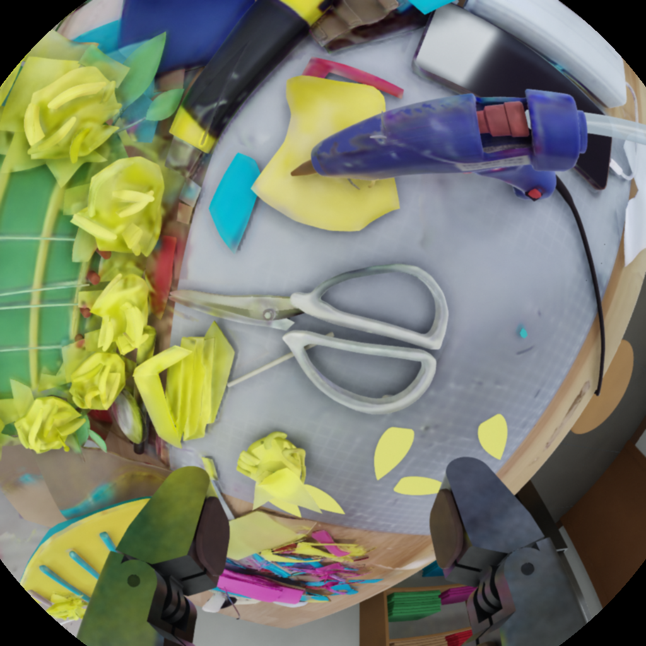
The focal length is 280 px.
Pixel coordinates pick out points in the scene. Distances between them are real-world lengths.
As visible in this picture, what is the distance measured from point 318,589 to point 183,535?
1.485 ft

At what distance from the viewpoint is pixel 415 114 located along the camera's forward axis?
0.065 m

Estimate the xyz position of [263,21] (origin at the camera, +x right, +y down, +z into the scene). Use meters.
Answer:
(-0.033, -0.168, 0.085)

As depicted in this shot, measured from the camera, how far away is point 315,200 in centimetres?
13.2

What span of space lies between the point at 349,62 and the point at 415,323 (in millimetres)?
163

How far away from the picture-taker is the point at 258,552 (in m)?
0.243

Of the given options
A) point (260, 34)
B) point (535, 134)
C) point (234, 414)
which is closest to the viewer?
point (535, 134)

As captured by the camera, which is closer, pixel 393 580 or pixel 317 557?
pixel 317 557

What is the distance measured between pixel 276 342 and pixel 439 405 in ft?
0.391

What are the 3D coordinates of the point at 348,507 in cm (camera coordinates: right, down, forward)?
(2.4, 17.2, 21.7)

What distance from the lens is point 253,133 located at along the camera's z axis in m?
0.126

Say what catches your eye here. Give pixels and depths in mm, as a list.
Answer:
- small yellow foam flower (270, 475): 164 mm
- blue hot glue gun (369, 145): 81 mm
- white scissors (289, 306): 153 mm
- red strip (341, 69): 107 mm

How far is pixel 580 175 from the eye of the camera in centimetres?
10.9

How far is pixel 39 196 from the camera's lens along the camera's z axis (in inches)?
2.90

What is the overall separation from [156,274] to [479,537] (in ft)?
0.697

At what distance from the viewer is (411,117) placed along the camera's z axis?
0.067 meters

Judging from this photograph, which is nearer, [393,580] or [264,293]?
[264,293]

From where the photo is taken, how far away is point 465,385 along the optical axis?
16.8 cm
